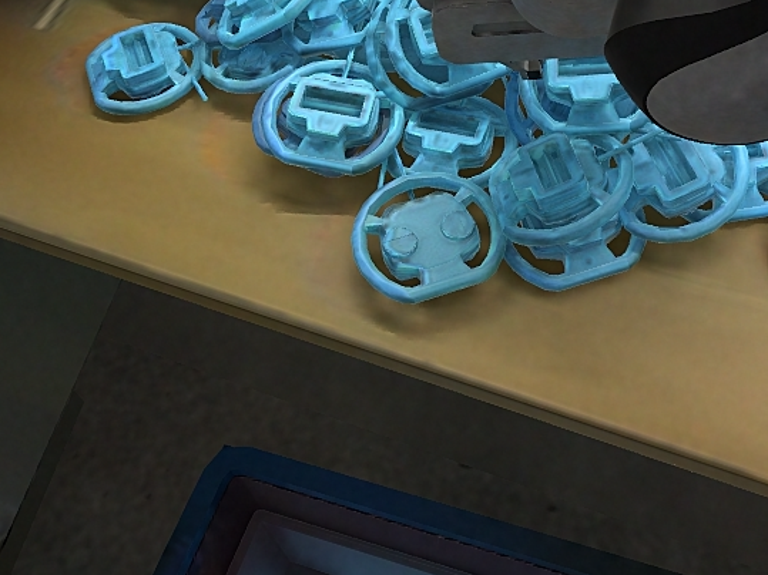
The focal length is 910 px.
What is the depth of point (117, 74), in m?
0.771
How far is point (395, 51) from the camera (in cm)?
68.5
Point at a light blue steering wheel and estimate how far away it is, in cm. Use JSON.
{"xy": [542, 174], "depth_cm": 63.5}
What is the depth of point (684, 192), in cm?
61.4
